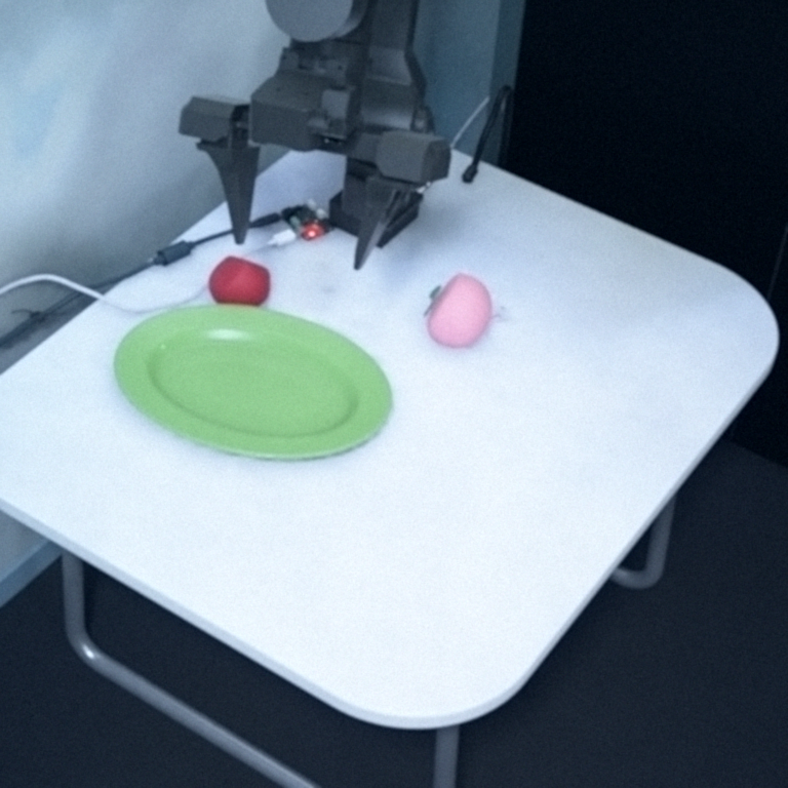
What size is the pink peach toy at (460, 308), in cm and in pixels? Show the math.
Actual size ≈ 6.3 cm
Edges: (431, 338), (485, 285)
Apparent size = sqrt((485 - 431)^2 + (338 - 285)^2) = 76 px
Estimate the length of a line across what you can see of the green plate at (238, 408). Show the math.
Actual size ≈ 22.9 cm
Edges: (115, 353), (390, 408)
Apparent size = sqrt((390 - 115)^2 + (408 - 353)^2) = 280 px
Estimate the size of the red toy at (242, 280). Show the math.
Actual size ≈ 5.4 cm
Edges: (208, 278), (270, 283)
Apparent size = sqrt((270 - 208)^2 + (283 - 278)^2) = 62 px
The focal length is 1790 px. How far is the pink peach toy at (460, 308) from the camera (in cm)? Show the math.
Distance from the camera = focal length * actual size / apparent size = 1790 * 6.3 / 76 = 148.4 cm
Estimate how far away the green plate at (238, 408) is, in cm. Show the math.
Distance from the camera = focal length * actual size / apparent size = 1790 * 22.9 / 280 = 146.4 cm
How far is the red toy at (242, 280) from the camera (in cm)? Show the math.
Distance from the camera = focal length * actual size / apparent size = 1790 * 5.4 / 62 = 155.9 cm
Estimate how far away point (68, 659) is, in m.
1.657
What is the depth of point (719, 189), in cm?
171.4
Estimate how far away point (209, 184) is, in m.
1.694
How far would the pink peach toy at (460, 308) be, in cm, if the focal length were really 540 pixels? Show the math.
Distance from the camera = focal length * actual size / apparent size = 540 * 6.3 / 76 = 44.8 cm
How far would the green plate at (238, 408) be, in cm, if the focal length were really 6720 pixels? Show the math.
Distance from the camera = focal length * actual size / apparent size = 6720 * 22.9 / 280 = 549.6 cm
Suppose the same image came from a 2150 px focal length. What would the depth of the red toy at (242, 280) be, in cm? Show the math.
Distance from the camera = focal length * actual size / apparent size = 2150 * 5.4 / 62 = 187.3 cm
